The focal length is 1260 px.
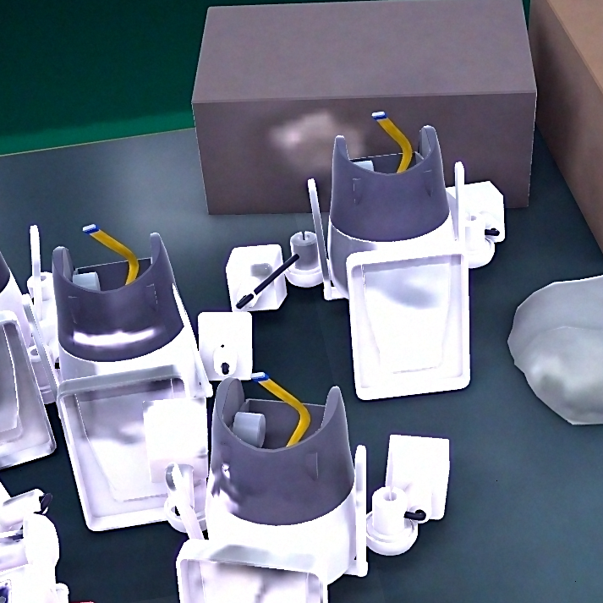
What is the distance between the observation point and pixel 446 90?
1.284 m

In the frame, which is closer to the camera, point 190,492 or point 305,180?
point 190,492

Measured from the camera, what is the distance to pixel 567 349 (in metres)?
1.168

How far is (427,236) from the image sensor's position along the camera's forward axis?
117.6cm

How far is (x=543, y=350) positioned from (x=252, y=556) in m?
0.415

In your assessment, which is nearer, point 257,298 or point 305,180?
point 257,298

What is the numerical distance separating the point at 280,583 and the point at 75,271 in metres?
0.370

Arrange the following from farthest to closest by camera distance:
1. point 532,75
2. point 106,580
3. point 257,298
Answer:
point 532,75 → point 257,298 → point 106,580

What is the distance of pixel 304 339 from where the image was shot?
1.258 metres

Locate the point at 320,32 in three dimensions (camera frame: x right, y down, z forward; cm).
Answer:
(2.1, -29.4, 137.9)

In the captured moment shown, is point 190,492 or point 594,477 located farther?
point 594,477

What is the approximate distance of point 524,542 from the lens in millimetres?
1067

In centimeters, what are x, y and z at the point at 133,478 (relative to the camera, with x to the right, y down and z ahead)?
(-14.5, 15.2, 108.5)

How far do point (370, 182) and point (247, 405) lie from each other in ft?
0.853

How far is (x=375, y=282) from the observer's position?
3.716ft

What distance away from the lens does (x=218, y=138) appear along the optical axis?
1330 mm

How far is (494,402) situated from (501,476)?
0.087 m

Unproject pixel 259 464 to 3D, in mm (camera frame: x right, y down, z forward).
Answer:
(-31, 120, 922)

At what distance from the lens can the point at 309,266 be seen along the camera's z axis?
4.102 ft

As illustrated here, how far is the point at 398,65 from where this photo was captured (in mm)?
1323

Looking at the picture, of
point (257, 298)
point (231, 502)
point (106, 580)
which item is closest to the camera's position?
point (231, 502)

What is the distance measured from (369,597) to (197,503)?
0.161m

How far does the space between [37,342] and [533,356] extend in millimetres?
460
